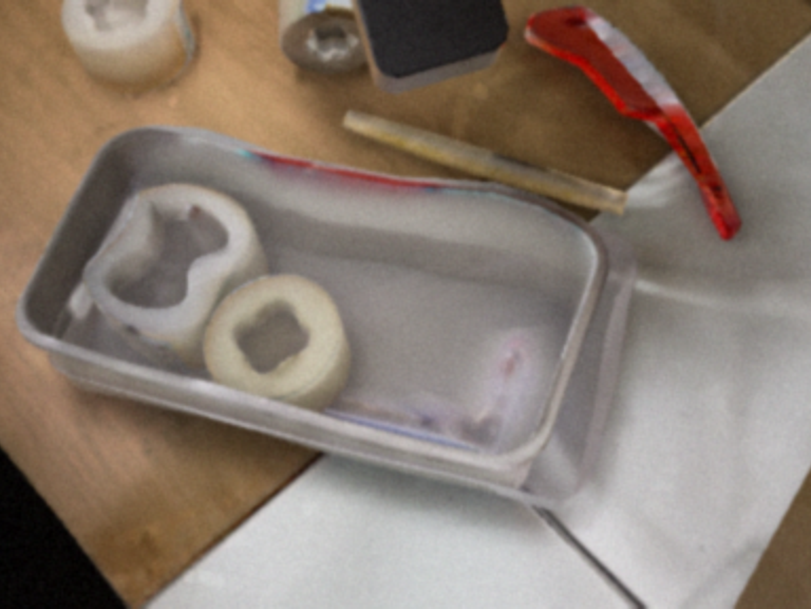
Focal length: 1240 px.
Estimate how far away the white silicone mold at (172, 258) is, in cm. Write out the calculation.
True size ~ 8.4 cm
Opposite edges: (124, 331), (217, 192)
Size in the image = sqrt((217 - 124)**2 + (331 - 192)**2) = 167 px
Depth = focal length * true size / size in the image = 1240 * 8.4 / 167 = 62.4 cm
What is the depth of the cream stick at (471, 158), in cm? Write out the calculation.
True size ~ 15.5 cm
Opposite edges: (344, 120), (625, 205)
Size in the image = sqrt((625 - 344)**2 + (205 - 120)**2) = 294 px
Depth = focal length * true size / size in the image = 1240 * 15.5 / 294 = 65.4 cm
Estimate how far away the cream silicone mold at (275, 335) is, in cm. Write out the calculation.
True size ~ 6.4 cm
Opposite edges: (211, 317), (337, 353)
Size in the image = sqrt((337 - 211)**2 + (353 - 317)**2) = 131 px
Depth = focal length * true size / size in the image = 1240 * 6.4 / 131 = 60.6 cm
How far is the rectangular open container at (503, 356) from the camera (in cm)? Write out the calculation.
True size ~ 27.4 cm
Opposite edges: (55, 226), (618, 370)
Size in the image = sqrt((618 - 55)**2 + (370 - 226)**2) = 581 px
Depth = focal length * true size / size in the image = 1240 * 27.4 / 581 = 58.5 cm
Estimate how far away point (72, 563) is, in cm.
107.8
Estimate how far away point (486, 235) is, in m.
0.582
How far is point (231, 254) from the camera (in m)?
0.598
